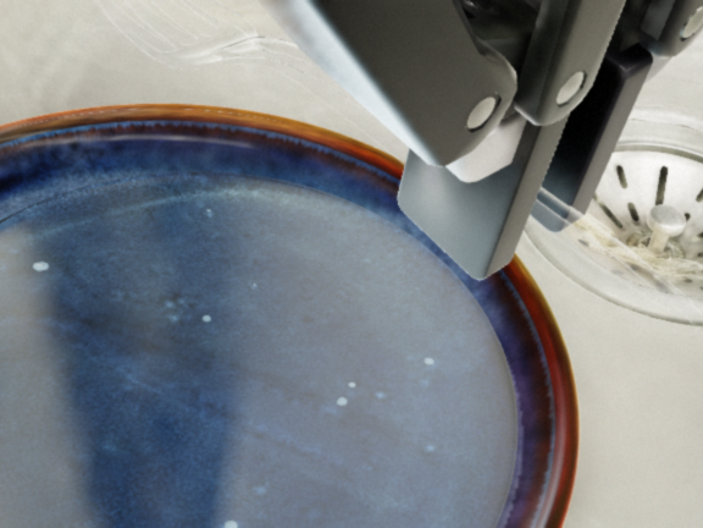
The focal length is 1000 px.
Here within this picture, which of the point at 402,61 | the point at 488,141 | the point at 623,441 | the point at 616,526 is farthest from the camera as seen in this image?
the point at 623,441

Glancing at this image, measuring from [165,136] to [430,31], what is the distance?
251mm

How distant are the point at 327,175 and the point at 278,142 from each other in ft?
0.068

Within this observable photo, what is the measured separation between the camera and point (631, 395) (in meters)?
0.306

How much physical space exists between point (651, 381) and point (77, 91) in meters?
0.239

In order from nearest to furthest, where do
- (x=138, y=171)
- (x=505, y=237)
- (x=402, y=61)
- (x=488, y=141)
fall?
(x=402, y=61), (x=488, y=141), (x=505, y=237), (x=138, y=171)

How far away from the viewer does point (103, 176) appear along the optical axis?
32.8 centimetres

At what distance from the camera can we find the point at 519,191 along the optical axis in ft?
0.483

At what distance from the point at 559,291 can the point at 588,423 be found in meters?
0.055

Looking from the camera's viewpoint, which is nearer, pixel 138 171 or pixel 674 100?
pixel 138 171

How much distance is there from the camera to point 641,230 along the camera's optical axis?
39.9 centimetres

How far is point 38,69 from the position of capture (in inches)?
15.30

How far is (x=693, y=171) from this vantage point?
40.6 cm

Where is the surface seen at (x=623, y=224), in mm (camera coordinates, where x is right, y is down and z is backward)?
(107, -16, -398)

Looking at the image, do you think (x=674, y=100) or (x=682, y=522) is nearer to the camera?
(x=682, y=522)

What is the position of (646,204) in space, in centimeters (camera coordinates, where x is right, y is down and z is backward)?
(11.8, -2.4, -40.4)

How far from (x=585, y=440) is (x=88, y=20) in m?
0.269

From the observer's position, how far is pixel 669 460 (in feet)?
0.947

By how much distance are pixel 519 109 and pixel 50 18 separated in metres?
0.322

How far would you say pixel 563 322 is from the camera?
32.7cm

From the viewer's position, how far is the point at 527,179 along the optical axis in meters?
0.146

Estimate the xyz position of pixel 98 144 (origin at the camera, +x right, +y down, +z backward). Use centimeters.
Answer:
(-8.4, -4.0, -33.1)

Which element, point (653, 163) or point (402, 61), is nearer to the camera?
point (402, 61)
